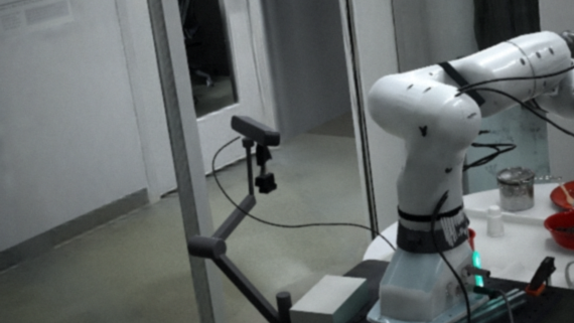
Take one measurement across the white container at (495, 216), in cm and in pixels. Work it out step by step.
Physical span ≈ 7.9 cm
Edges: (495, 205), (495, 237)
Span in pixels = 237 − 205 = 32 px
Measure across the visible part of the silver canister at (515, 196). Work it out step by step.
Physical span ≈ 8.7 cm
Edges: (499, 197), (533, 195)
Span in pixels = √((533 − 499)² + (197 − 195)²) = 34 px
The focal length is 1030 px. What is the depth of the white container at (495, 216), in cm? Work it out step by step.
Depth = focal length × physical span ÷ span in pixels = 1030 × 7.9 ÷ 32 = 254.3 cm
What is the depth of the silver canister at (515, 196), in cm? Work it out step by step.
Depth = focal length × physical span ÷ span in pixels = 1030 × 8.7 ÷ 34 = 263.6 cm
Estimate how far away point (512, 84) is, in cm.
173.5
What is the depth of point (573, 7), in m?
3.292
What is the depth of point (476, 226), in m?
2.607
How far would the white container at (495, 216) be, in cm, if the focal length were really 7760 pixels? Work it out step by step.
Depth = focal length × physical span ÷ span in pixels = 7760 × 7.9 ÷ 32 = 1915.8 cm
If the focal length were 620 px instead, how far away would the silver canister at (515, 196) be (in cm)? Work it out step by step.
Depth = focal length × physical span ÷ span in pixels = 620 × 8.7 ÷ 34 = 158.6 cm
